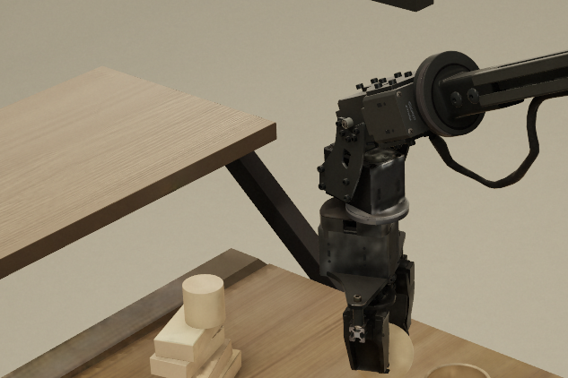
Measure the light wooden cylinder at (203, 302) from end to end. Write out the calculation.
Real size ≈ 4.0 cm
Edges: (202, 274), (205, 328)
Size in pixels = √((205 − 202)² + (328 − 274)²) = 54 px
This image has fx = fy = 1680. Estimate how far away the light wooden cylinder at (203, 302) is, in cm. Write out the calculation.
Distance = focal length × real size ÷ size in pixels = 1680 × 4.0 ÷ 54 = 124.4 cm
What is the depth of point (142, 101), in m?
1.376
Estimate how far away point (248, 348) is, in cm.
129.4
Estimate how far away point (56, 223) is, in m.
1.191
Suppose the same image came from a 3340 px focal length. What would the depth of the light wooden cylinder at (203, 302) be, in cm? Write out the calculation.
Distance = focal length × real size ÷ size in pixels = 3340 × 4.0 ÷ 54 = 247.4 cm
